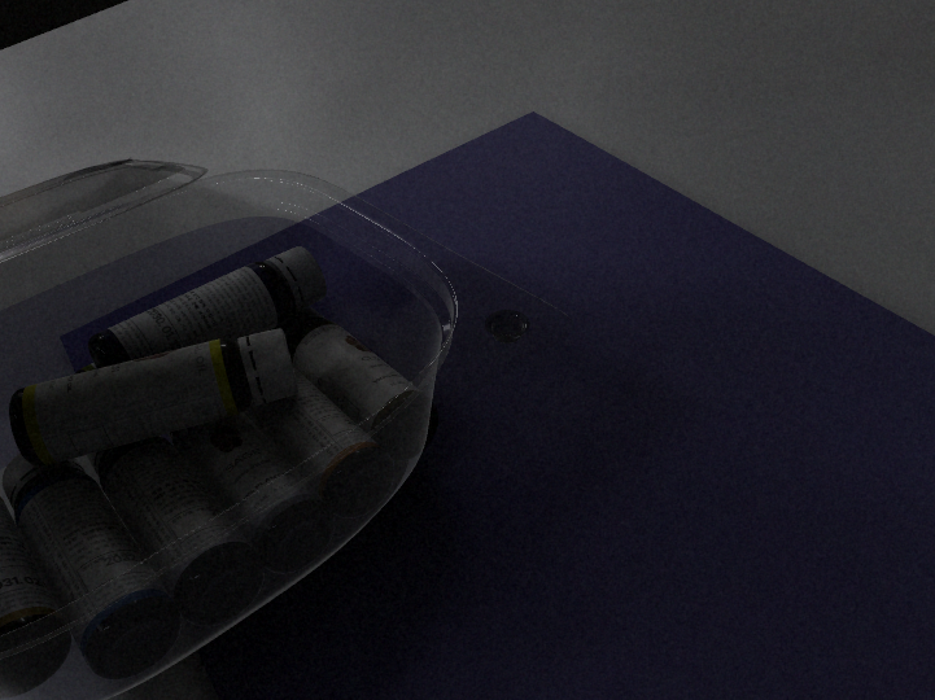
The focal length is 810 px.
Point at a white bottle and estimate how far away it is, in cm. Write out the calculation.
Position in the image: (113, 414)
Edges: (119, 363), (138, 440)
Size in the image = sqrt((138 - 119)**2 + (440 - 363)**2) = 79 px
Actual size ~ 2.3 cm
Depth = focal length * actual size / size in the image = 810 * 2.3 / 79 = 23.6 cm
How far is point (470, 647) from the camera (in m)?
0.23
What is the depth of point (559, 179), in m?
0.39
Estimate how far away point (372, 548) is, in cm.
25.3
